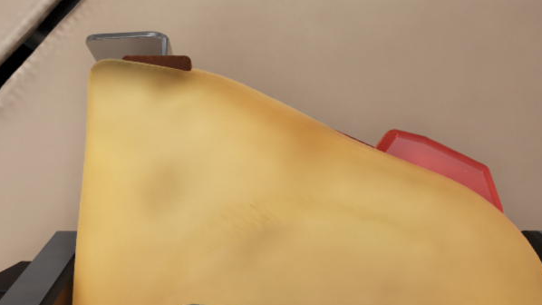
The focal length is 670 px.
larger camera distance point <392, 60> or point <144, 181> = point <392, 60>
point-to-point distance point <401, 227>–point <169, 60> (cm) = 3.9
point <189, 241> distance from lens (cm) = 8.5
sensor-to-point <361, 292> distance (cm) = 8.3
